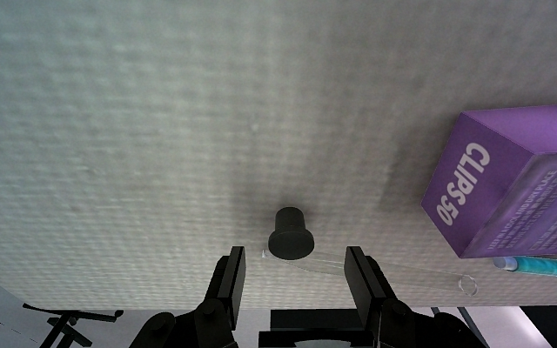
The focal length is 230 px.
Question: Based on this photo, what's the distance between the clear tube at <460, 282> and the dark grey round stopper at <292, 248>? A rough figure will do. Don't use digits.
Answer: Seventeen centimetres.

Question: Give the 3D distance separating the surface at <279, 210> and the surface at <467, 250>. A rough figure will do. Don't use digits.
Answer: Eleven centimetres.

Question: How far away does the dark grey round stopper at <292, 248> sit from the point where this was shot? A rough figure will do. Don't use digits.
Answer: Fifteen centimetres.

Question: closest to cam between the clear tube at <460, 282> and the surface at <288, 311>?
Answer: The clear tube at <460, 282>.

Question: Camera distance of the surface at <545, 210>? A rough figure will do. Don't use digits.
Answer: Eleven centimetres.

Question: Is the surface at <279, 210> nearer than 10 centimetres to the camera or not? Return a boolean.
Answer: False

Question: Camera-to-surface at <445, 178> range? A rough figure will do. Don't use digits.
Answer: Fourteen centimetres.

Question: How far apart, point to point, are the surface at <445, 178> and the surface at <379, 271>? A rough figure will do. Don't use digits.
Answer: Seven centimetres.

